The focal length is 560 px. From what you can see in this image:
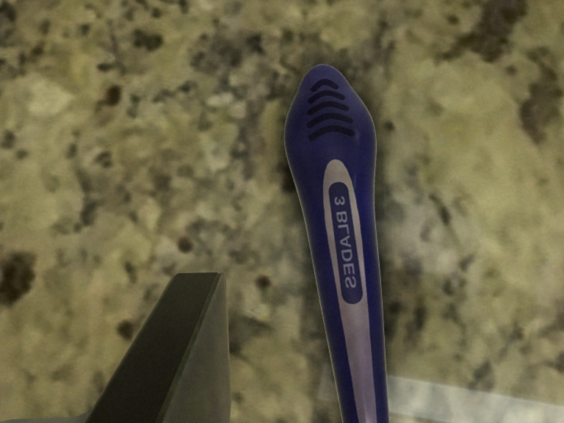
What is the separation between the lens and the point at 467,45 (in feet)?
0.445

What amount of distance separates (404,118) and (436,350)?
5.6 cm

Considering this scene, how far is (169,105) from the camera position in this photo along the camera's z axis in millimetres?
138

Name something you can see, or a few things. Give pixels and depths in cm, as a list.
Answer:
- blue razor (324, 190): 11.8 cm

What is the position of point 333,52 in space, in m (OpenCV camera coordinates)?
(0.013, -0.039, 0.137)

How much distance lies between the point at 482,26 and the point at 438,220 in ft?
0.163

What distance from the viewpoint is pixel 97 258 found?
135 millimetres

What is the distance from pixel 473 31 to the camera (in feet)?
0.446

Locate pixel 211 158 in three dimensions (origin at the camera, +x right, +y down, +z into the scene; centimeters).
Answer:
(-1.7, -1.3, 13.6)

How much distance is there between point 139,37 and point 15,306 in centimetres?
7.1

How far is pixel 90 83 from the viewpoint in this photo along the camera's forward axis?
14.0 cm

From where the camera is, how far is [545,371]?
127 millimetres

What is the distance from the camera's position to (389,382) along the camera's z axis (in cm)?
12.9

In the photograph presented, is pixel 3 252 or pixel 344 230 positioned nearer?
pixel 344 230

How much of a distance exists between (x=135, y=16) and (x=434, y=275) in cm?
9.7

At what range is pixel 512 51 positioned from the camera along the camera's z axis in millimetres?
135
